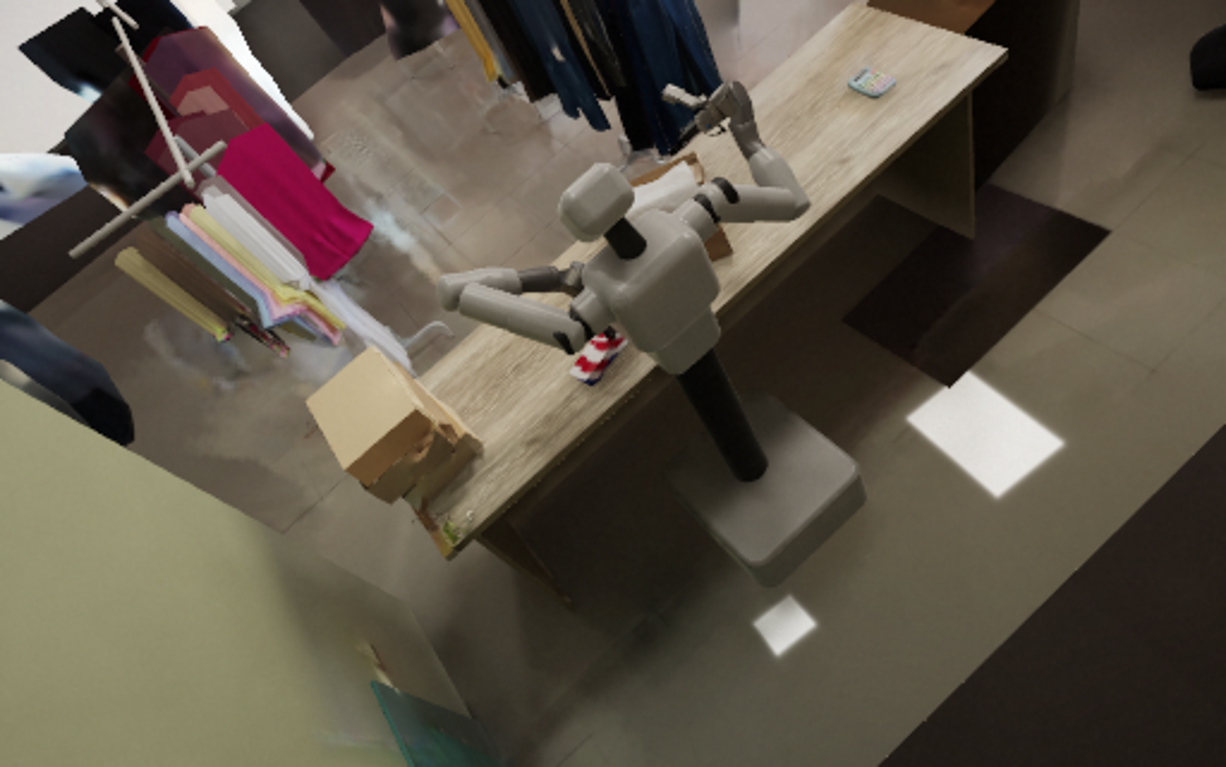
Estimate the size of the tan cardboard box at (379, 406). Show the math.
Physical span ≈ 25.1 cm
Endpoints: (332, 447), (407, 383)
Span in the image = sqrt((407 - 332)^2 + (447 - 383)^2) = 99 px
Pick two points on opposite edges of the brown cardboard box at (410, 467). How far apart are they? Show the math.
Physical span ≈ 24.1 cm
Endpoints: (373, 495), (449, 440)
Span in the image = sqrt((449 - 373)^2 + (495 - 440)^2) = 94 px
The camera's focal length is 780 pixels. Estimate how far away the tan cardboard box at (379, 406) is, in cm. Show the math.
Distance from the camera = focal length * physical span / span in the image = 780 * 25.1 / 99 = 197.8 cm
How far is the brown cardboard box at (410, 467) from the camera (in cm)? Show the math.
Distance from the camera = focal length * physical span / span in the image = 780 * 24.1 / 94 = 200.0 cm
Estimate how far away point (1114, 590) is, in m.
2.214
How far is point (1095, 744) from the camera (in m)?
2.046
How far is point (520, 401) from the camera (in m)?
2.272
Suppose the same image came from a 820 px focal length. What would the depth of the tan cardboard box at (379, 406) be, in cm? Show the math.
Distance from the camera = focal length * physical span / span in the image = 820 * 25.1 / 99 = 207.9 cm
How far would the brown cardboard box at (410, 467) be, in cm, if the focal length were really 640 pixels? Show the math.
Distance from the camera = focal length * physical span / span in the image = 640 * 24.1 / 94 = 164.1 cm
